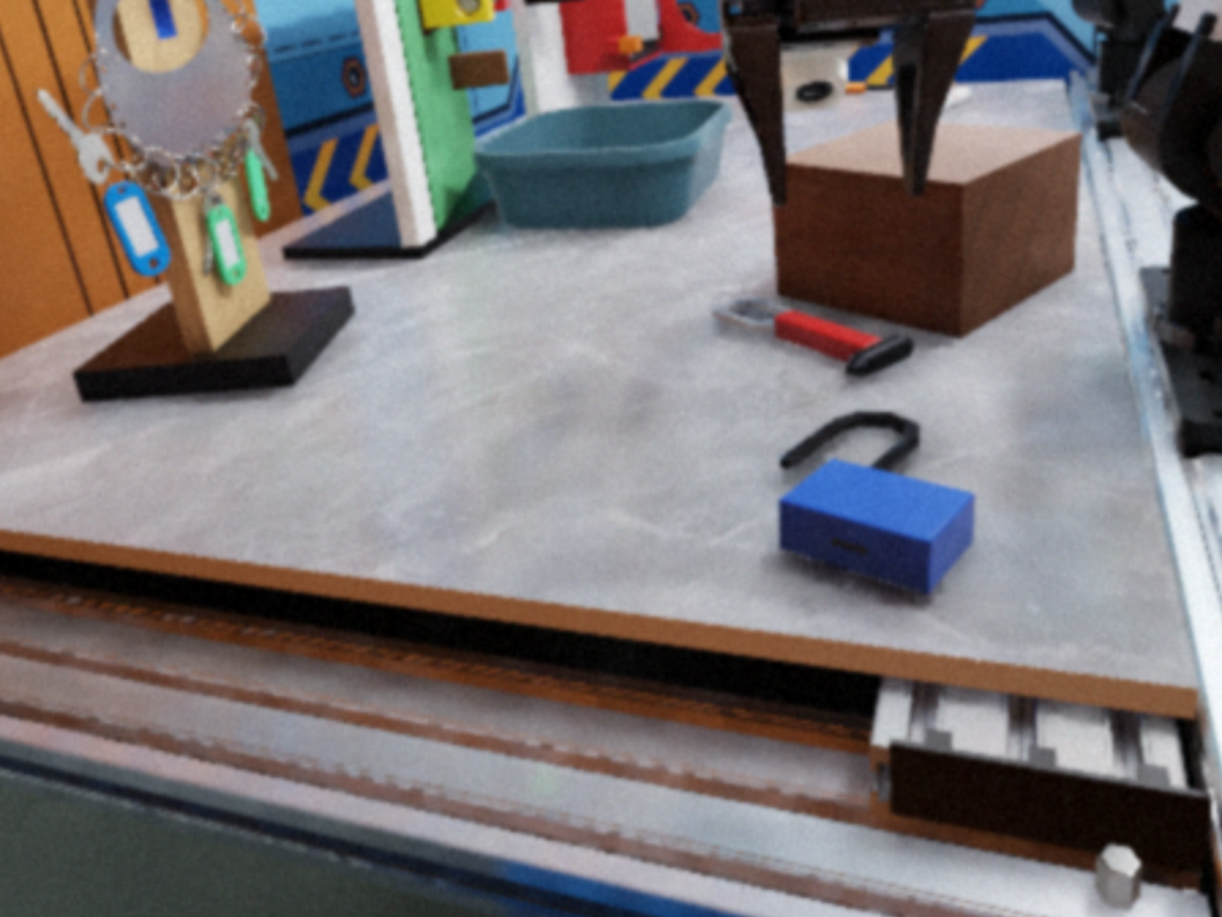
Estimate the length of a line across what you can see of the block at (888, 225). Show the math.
Actual span ≈ 18.5 cm
Opposite edges: (772, 219), (1075, 237)
Span in the image = √((1075 − 772)² + (237 − 219)²) = 304 px
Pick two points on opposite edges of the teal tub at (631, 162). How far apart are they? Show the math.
Actual span ≈ 22.0 cm
Opposite edges: (474, 165), (719, 165)
Span in the image = 719 − 474 = 245 px
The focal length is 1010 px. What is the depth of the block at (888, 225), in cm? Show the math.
Distance from the camera = focal length × actual span / span in the image = 1010 × 18.5 / 304 = 61.5 cm
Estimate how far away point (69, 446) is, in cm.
55.2
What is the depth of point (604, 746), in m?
0.368
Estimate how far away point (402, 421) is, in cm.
53.7
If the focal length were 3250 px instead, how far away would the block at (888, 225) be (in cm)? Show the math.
Distance from the camera = focal length × actual span / span in the image = 3250 × 18.5 / 304 = 197.8 cm
